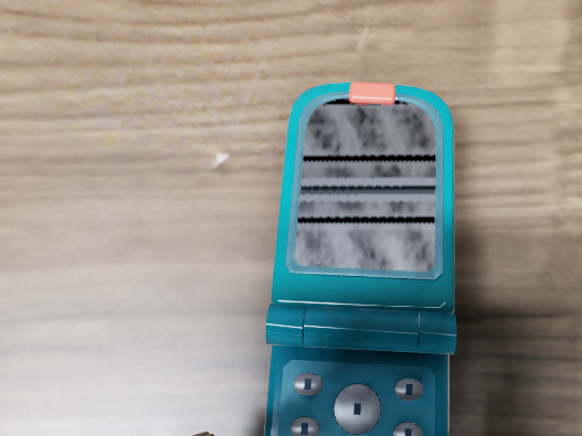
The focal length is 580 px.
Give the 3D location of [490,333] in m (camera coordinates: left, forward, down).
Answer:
(-0.062, 0.176, 0.036)

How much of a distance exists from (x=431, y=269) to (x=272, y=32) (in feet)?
0.34

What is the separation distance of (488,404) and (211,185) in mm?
111

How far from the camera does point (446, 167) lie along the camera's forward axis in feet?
0.54

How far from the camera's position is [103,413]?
0.18 metres

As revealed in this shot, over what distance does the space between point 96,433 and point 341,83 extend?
0.13 meters

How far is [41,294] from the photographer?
0.20 metres

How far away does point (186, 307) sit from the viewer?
189 millimetres

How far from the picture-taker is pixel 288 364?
0.532 feet

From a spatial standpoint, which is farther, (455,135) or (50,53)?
(50,53)

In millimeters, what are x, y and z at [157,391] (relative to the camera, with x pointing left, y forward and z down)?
(39, 185, 51)

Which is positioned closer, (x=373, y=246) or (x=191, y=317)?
(x=373, y=246)

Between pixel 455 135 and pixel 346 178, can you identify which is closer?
pixel 346 178

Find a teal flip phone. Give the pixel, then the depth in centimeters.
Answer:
(352, 326), 15.4 centimeters

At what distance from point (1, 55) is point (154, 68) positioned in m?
0.06

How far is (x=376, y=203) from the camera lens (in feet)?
0.54

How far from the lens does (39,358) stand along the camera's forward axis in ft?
0.63

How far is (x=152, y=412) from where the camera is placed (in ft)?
0.60
